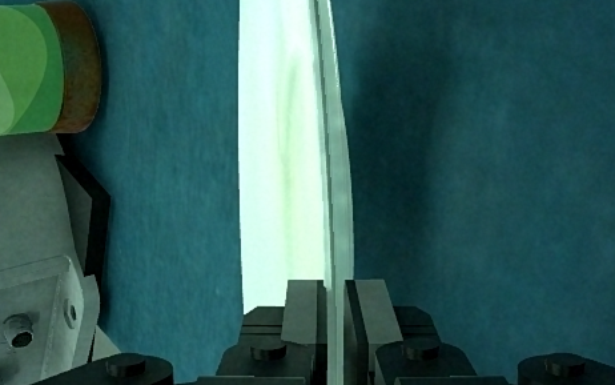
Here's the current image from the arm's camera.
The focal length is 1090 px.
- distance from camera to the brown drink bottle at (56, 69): 52.8 cm
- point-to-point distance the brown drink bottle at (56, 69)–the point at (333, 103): 35.4 cm
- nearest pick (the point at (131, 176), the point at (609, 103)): the point at (609, 103)
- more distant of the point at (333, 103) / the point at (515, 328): the point at (515, 328)
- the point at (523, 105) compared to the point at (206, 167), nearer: the point at (523, 105)
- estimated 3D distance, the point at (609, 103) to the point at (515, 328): 7.7 cm
